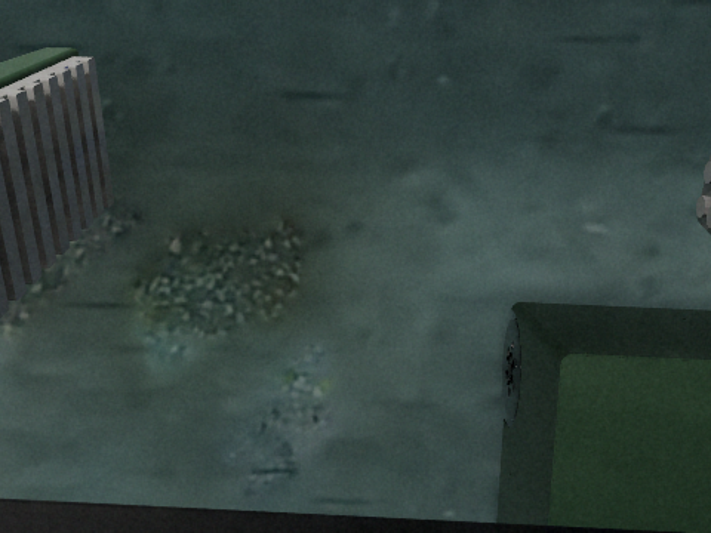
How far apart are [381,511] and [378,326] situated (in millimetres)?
264

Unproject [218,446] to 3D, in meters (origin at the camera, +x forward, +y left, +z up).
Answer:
(1.034, 0.191, -0.251)

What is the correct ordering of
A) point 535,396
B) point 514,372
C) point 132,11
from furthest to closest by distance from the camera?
point 132,11 → point 514,372 → point 535,396

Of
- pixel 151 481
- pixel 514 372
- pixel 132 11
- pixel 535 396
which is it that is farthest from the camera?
pixel 151 481

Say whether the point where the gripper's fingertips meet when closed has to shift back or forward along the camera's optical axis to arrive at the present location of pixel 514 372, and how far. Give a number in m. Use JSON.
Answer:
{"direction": "forward", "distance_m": 0.774}

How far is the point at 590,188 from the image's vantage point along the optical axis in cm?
96.8

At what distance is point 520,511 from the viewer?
0.818 metres

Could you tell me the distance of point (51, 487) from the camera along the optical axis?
105.1 centimetres

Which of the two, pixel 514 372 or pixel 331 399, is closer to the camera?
pixel 514 372

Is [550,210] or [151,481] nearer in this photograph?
[550,210]

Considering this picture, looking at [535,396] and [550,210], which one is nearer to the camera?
[535,396]

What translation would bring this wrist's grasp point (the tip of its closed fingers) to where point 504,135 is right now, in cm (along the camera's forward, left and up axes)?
(84.3, -18.7, 14.6)

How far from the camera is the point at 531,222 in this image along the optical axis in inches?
38.47

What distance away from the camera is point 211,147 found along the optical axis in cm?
98.0

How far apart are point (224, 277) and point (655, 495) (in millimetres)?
589

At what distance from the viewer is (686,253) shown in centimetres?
97.5

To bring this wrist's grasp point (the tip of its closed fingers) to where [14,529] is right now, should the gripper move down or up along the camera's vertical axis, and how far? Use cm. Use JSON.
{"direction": "down", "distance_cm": 3.3}

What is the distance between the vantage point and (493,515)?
3.385 ft

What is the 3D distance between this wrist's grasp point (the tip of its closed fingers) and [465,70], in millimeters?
876

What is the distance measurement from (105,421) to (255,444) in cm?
21.2

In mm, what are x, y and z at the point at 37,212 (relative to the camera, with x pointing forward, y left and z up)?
(89, 38, 6)

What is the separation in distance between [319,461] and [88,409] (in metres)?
0.330

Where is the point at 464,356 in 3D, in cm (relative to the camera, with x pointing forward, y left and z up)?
(100.4, -14.8, -12.2)

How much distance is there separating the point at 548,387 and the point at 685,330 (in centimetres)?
18.9

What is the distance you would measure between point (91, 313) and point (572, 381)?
657mm

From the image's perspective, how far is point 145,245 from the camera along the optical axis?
3.282ft

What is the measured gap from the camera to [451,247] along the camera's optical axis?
38.79 inches
